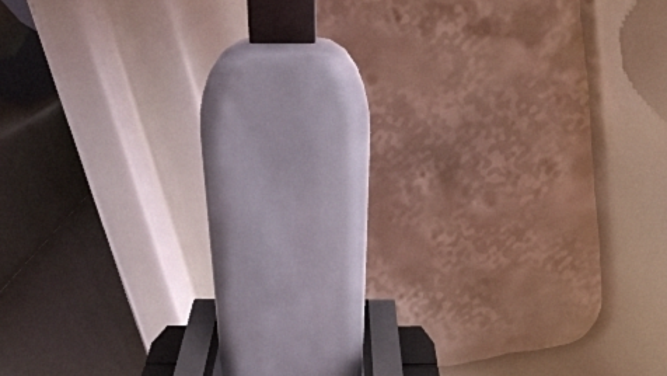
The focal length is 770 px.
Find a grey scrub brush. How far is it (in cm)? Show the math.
Location: (286, 249)
Opposite edges: (202, 96), (365, 96)
Span in the image = 365 − 202 = 163 px
True span ≈ 2.5 cm
Distance = focal length × true span ÷ span in the image = 770 × 2.5 ÷ 163 = 11.8 cm
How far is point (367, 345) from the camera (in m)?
0.137
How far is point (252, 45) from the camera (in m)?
0.115
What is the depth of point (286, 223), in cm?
12.4
